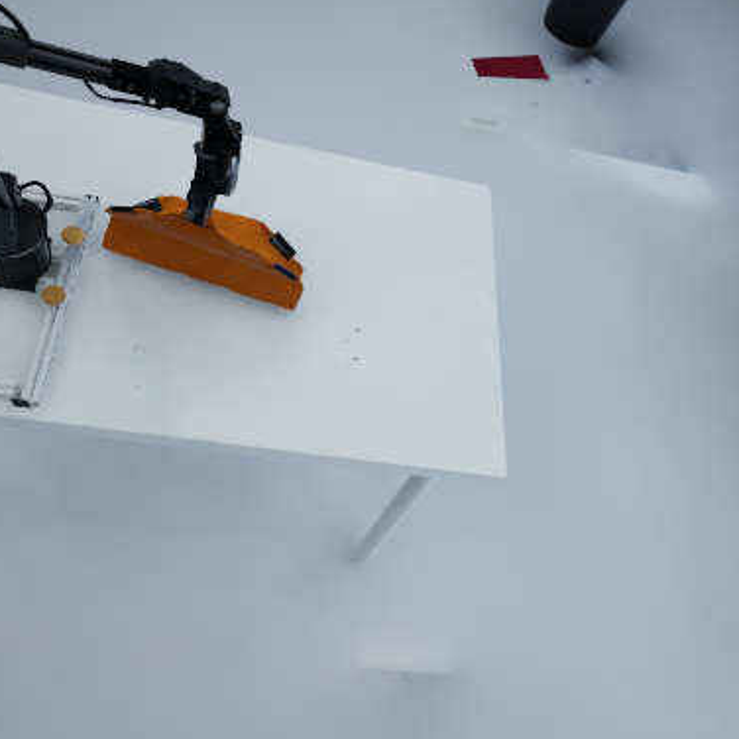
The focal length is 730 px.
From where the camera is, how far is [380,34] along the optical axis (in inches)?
102.63

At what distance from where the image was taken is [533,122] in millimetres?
2556

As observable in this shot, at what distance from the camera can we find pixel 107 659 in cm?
149.6

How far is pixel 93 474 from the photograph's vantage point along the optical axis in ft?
5.433

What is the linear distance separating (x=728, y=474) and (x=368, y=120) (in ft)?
5.064

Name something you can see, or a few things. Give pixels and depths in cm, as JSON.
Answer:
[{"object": "orange cloth", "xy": [162, 242], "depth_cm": 102.8}]

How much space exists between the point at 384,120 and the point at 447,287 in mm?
1399

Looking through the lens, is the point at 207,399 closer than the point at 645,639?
Yes

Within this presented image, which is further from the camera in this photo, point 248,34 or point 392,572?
point 248,34

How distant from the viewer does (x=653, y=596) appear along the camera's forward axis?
1799mm

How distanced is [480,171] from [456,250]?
1.256 meters

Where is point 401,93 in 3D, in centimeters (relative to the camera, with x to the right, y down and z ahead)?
(11.3, -96.1, 247.8)

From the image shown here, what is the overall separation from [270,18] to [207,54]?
311 millimetres

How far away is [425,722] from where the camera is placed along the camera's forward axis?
1.562 metres

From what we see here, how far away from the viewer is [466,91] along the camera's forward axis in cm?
255.9

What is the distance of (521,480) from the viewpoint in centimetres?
187.2

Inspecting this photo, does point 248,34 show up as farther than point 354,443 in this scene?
Yes

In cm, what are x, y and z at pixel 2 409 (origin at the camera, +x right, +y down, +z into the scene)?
(-46.0, 4.9, 94.1)
